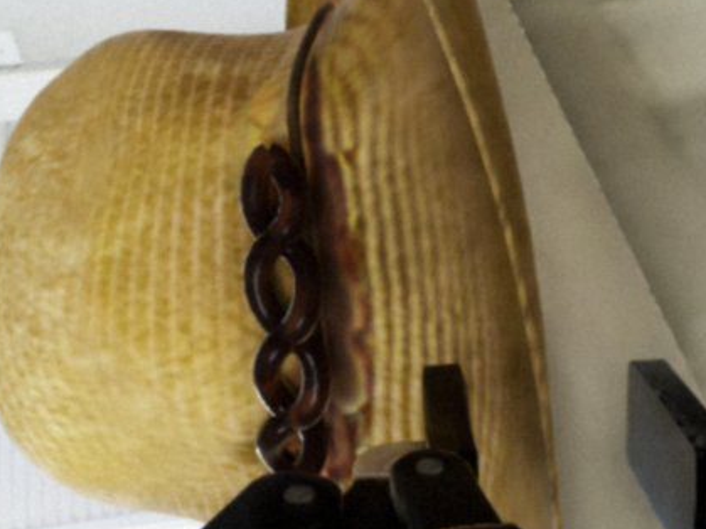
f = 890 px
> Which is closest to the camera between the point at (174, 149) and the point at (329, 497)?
point at (329, 497)
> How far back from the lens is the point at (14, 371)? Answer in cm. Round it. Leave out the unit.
22
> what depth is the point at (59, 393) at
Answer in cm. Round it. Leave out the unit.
22
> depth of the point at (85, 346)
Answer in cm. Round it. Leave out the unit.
21
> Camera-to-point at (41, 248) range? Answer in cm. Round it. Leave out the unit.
21
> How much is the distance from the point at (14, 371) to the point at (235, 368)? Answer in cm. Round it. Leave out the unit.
6
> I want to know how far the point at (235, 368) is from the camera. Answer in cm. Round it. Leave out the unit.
21
